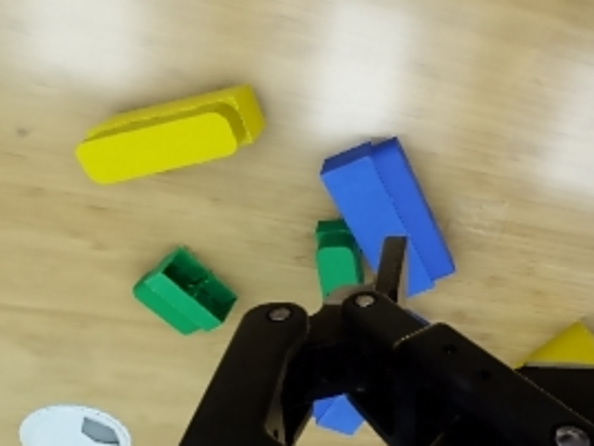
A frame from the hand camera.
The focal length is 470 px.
**Give me the direct distance from the grommet cap at pixel (54, 433) to the large blue block at pixel (372, 204). I need it in centimeters. Round it.**
It's about 40 centimetres.

**Can you estimate how far the yellow block at pixel (184, 140) is from the spot at pixel (478, 120) in centimeters? Round it.**
That's roughly 20 centimetres.

**Is the yellow block at pixel (184, 140) farther from the camera than the grommet cap at pixel (54, 433), or is it the other way around?**
I'd go with the grommet cap.

**i need the depth for the large blue block at pixel (372, 204)
I need it in centimeters. Round it.**
Roughly 34 centimetres.

**In three-dimensional space, how far apart are the spot at pixel (60, 213) and the spot at pixel (292, 175) in centimeters? Round it.**
Estimated: 17 centimetres.

**Can you tell how far the spot at pixel (60, 213) is from the camera in centimeters? Round it.**
Close to 43 centimetres.

**Between the spot at pixel (288, 162) and the spot at pixel (186, 409), how far is it in centimeters? Round it.**
Just about 28 centimetres.

**If you measured straight from the spot at pixel (564, 60) to the spot at pixel (389, 107) with a ruler, what would you get in centimeters? Round it.**
Around 13 centimetres, point to point.

